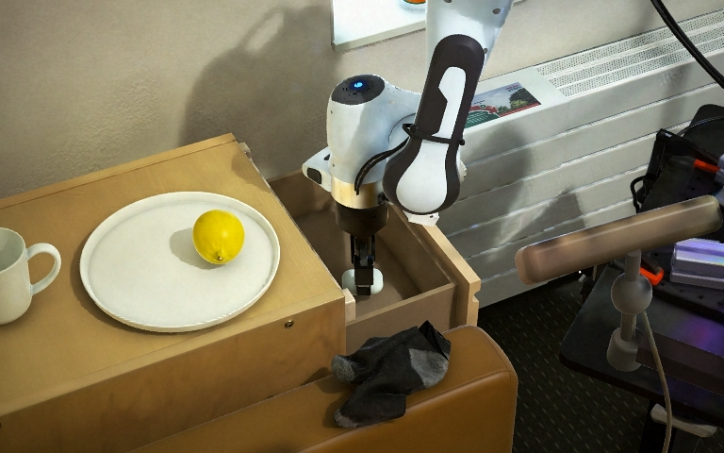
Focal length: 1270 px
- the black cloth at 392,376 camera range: 1.54 meters
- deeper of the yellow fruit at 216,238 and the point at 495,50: the point at 495,50
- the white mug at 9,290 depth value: 1.57 meters
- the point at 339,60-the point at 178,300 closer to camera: the point at 178,300
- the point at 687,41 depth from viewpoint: 1.35 meters
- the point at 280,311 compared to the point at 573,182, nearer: the point at 280,311
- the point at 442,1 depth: 1.50 meters
